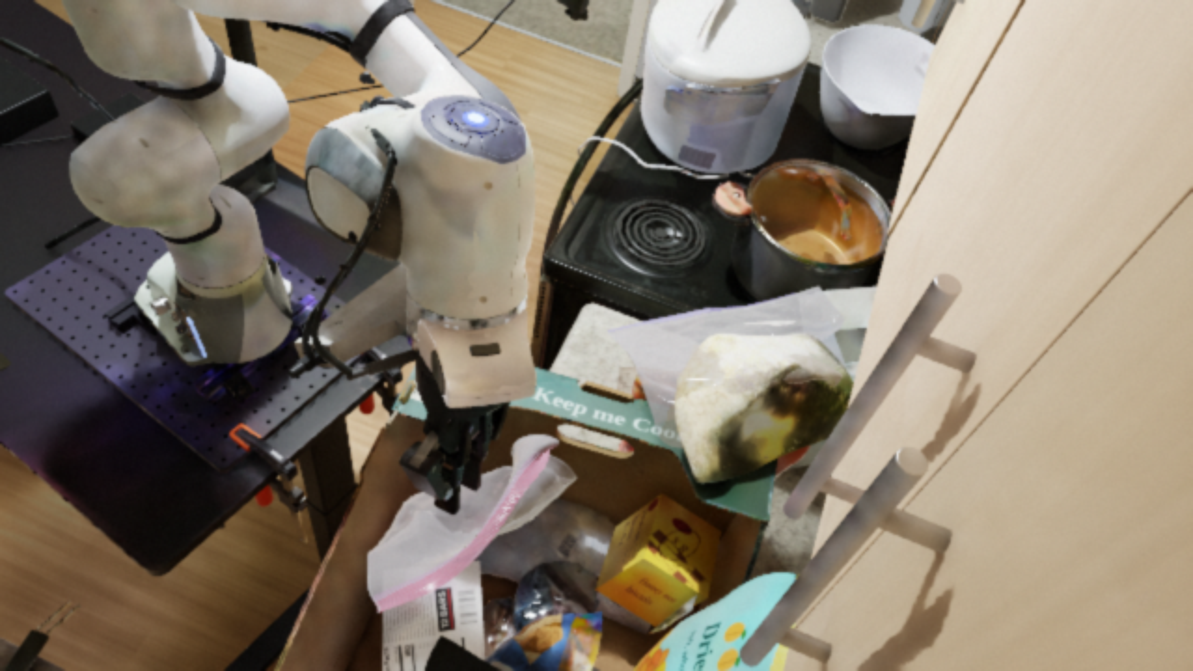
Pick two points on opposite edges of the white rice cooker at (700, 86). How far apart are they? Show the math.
Actual span: about 25.2 cm
Edges: (643, 86), (797, 86)
Span in the image = 797 - 643 = 154 px
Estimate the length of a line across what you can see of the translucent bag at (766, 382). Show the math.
Actual span: about 22.2 cm
Edges: (650, 407), (844, 367)
Span in the image = sqrt((844 - 650)^2 + (407 - 367)^2) = 198 px
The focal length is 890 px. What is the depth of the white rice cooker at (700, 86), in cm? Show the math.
Distance from the camera = focal length * actual span / span in the image = 890 * 25.2 / 154 = 145.6 cm
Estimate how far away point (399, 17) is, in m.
0.697
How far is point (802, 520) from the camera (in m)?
1.243
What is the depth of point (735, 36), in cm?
140.1
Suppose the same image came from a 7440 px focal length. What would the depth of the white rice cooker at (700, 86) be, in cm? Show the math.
Distance from the camera = focal length * actual span / span in the image = 7440 * 25.2 / 154 = 1217.5 cm
